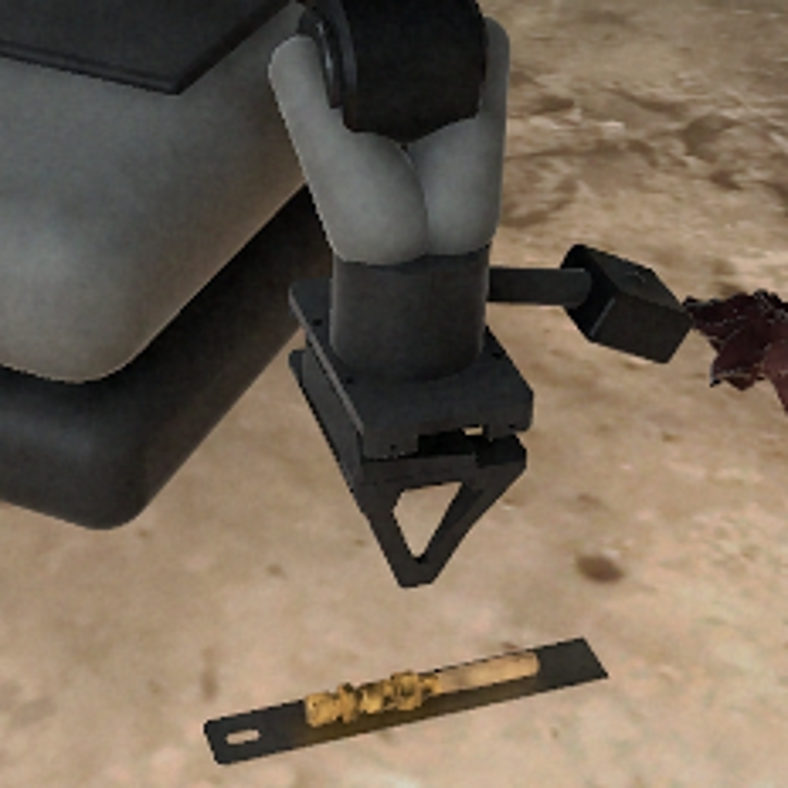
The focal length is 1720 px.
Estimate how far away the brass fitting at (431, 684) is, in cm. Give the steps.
Physical size: about 10.9 cm
Endpoints: (305, 711), (536, 662)
Apparent size = sqrt((536 - 305)^2 + (711 - 662)^2) = 236 px
Depth = focal length * physical size / apparent size = 1720 * 10.9 / 236 = 79.4 cm
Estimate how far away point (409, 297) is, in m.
0.597
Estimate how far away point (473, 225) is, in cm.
59.5
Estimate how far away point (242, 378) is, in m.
0.840
